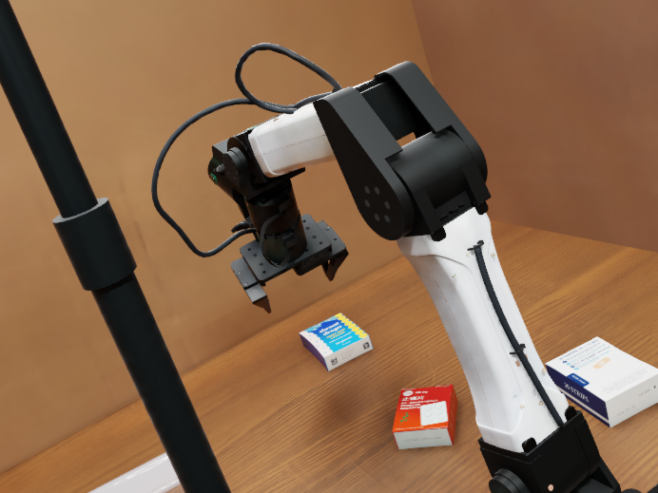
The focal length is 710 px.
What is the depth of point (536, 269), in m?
1.197
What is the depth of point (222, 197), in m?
1.250
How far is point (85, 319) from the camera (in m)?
1.173
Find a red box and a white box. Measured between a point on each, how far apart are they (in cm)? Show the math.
Red box: at (421, 426), depth ≈ 86.6 cm
White box: at (603, 366), depth ≈ 84.9 cm
Offset across the image ≈ 22.7 cm
Depth offset = 86.6 − 84.9 = 1.7 cm
Straight-line distance = √(offset across the image² + depth offset²) = √(22.7² + 1.7²) = 22.8 cm
